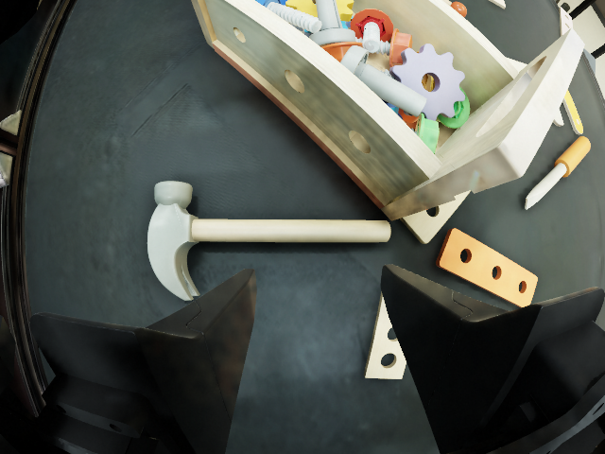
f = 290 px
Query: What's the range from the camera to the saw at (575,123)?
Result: Approximately 20.8 cm
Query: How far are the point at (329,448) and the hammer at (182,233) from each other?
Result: Approximately 19.7 cm
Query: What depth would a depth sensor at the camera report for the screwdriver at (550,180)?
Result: Approximately 18.8 cm
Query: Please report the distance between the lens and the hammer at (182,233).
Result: Approximately 16.2 cm
